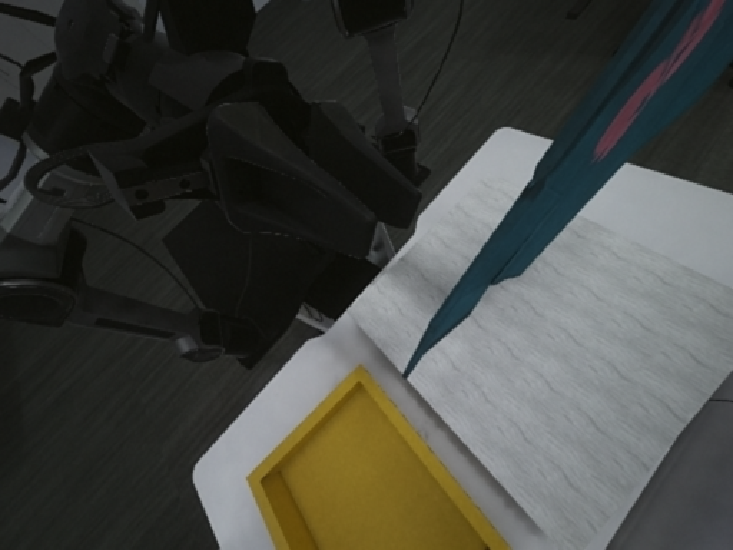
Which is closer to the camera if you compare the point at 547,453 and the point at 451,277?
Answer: point at 547,453
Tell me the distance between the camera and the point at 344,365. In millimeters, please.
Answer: 576
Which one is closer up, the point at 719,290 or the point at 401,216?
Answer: point at 401,216
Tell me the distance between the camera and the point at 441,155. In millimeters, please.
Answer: 1696
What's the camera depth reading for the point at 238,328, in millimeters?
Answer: 574
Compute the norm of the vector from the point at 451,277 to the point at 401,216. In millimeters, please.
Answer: 380
